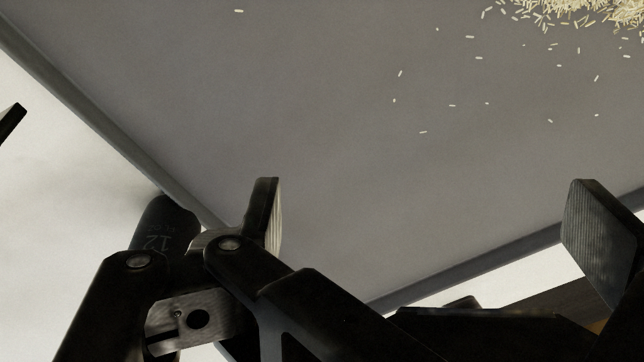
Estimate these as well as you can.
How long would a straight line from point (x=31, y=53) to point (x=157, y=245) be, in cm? 18.9cm.
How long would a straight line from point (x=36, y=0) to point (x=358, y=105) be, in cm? 27.2cm.
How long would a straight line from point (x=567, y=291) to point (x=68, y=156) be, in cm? 180.3cm.
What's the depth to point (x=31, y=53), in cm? 43.2cm.
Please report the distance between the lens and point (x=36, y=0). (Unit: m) 0.412m.
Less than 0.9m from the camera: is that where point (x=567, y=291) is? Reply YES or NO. NO.
